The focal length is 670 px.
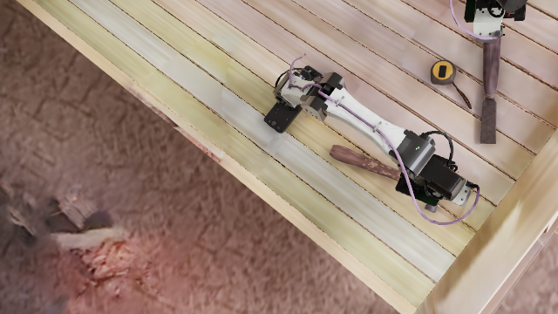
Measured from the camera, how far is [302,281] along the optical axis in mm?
2451

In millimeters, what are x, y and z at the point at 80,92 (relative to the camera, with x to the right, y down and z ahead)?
(-867, -280, 2945)

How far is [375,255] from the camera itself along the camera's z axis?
1.709 metres

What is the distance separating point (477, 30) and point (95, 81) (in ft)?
6.337

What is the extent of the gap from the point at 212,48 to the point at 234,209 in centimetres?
78.5

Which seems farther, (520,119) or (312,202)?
(312,202)

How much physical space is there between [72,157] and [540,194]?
2150 mm

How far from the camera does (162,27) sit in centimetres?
209.6

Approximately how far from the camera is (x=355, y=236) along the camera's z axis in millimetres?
1738

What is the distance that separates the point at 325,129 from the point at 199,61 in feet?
1.514

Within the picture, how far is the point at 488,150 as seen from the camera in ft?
5.530

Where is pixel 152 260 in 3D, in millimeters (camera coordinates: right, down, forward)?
(-498, 405, 2643)

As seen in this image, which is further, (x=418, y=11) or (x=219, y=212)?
(x=219, y=212)

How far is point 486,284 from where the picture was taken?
3.883ft

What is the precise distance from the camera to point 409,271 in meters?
1.673

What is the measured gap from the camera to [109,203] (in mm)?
2763

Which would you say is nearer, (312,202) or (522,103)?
(522,103)
